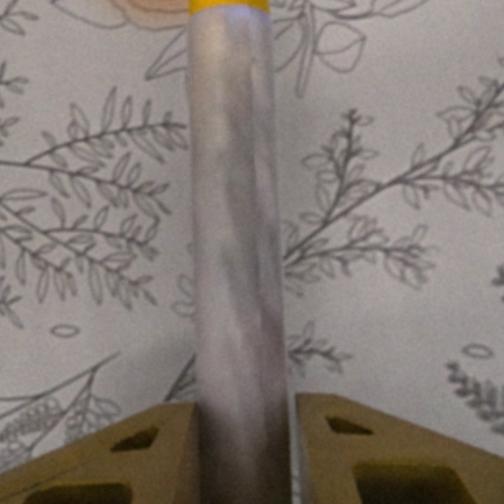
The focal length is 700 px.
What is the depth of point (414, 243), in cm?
13.2
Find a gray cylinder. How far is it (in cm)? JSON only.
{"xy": [229, 22], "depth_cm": 9.6}
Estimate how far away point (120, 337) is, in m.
0.140
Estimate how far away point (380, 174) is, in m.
0.133
